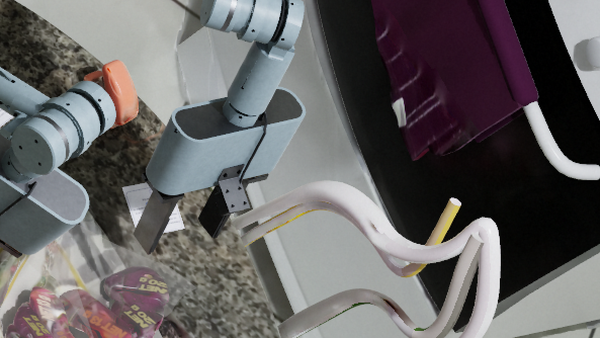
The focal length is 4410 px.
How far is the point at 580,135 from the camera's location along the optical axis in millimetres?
5106

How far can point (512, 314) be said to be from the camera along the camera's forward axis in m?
5.597

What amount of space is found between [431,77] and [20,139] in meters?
1.301

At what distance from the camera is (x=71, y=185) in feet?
13.616

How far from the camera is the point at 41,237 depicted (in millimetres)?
4158

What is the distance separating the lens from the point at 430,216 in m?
5.358

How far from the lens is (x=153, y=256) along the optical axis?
4629 mm

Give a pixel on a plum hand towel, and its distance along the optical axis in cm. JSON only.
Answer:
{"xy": [463, 58], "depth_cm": 514.1}

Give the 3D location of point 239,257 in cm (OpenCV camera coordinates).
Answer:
(-6.5, 9.4, 468.9)

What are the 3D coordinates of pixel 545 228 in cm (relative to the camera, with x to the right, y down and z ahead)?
(29.1, 7.0, 520.5)

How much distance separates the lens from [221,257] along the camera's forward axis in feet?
15.341

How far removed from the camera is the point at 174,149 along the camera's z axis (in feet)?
14.379
